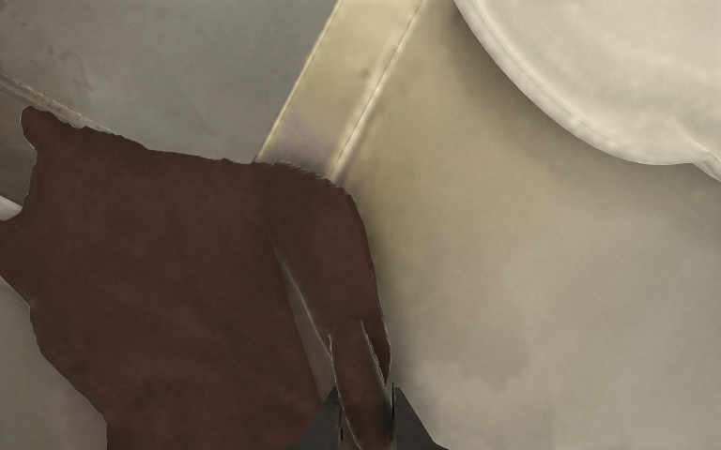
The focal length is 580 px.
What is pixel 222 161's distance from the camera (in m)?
0.179

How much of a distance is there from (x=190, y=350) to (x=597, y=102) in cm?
14.2

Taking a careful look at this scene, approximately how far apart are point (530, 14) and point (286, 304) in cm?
11.1

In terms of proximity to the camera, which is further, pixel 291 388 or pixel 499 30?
pixel 291 388

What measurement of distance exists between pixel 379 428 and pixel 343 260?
4.3cm

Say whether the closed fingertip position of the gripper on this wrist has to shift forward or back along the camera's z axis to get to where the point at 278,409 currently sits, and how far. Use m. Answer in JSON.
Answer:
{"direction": "forward", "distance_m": 0.035}

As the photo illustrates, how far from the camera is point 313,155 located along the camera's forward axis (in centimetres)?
18.4

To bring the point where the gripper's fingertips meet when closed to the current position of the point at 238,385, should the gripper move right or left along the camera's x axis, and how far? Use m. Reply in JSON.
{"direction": "left", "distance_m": 0.039}

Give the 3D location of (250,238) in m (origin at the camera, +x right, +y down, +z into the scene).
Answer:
(-0.033, 0.004, 0.172)

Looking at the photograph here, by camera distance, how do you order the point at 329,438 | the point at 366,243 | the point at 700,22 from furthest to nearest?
1. the point at 700,22
2. the point at 366,243
3. the point at 329,438

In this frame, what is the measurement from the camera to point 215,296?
0.583 ft

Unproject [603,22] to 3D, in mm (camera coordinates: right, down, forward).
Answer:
(74, -61, 176)

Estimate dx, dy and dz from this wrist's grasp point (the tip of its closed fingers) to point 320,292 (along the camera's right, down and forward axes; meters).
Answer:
(-0.011, -0.023, 0.005)

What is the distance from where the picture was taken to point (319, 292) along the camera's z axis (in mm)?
147

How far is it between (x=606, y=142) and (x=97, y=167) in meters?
0.145

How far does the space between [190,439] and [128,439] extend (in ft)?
0.066

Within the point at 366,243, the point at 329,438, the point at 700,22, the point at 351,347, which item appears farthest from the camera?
the point at 700,22

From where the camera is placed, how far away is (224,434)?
0.182 meters

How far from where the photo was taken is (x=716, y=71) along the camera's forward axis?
176 mm

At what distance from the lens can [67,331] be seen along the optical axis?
0.181 m

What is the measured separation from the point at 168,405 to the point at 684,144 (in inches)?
6.52

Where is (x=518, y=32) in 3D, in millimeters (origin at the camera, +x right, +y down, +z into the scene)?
(45, -54, 163)

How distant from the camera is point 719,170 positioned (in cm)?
14.1

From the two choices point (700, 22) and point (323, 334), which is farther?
point (700, 22)

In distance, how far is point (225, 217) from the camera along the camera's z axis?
17.4cm

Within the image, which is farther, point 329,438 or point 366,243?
point 366,243

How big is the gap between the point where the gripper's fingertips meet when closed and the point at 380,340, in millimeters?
12
